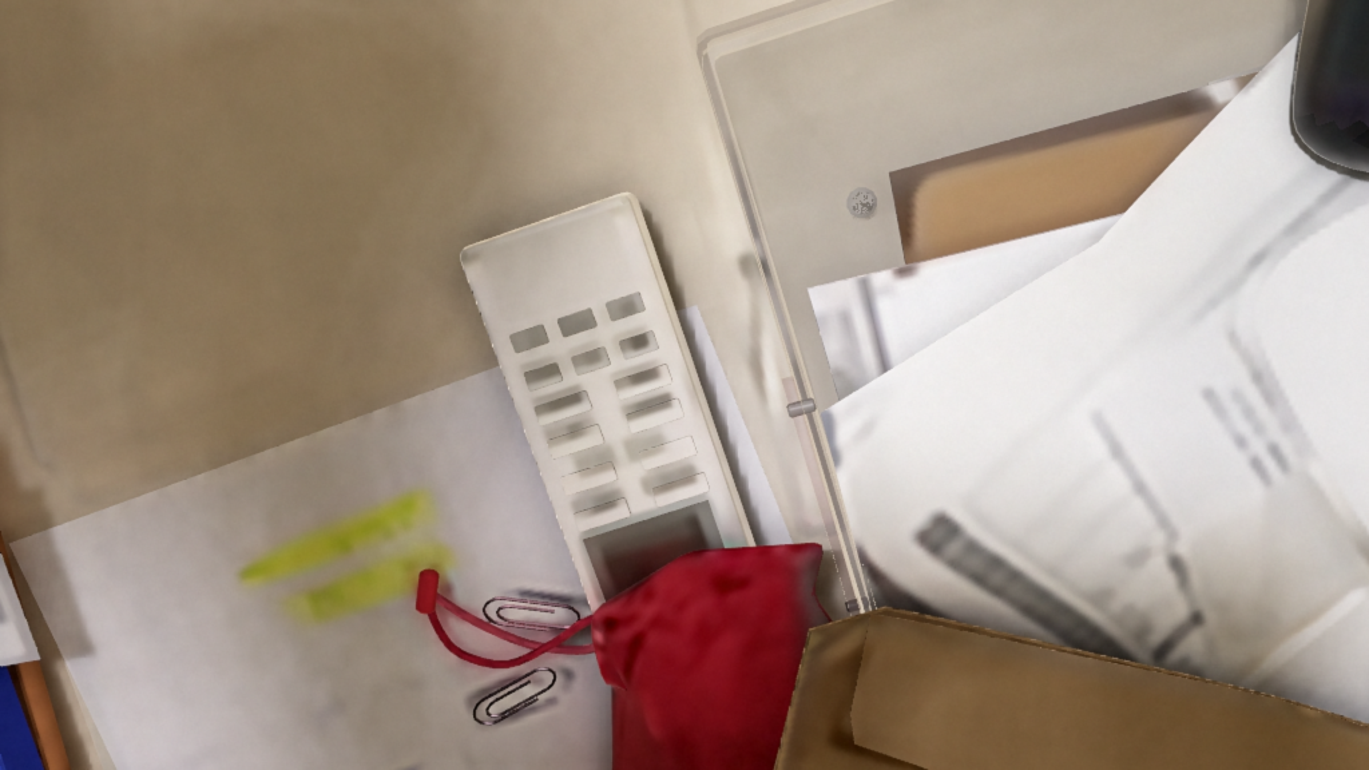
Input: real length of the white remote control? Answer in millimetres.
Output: It measures roughly 91 millimeters.
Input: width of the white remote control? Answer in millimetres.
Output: Roughly 45 millimeters.
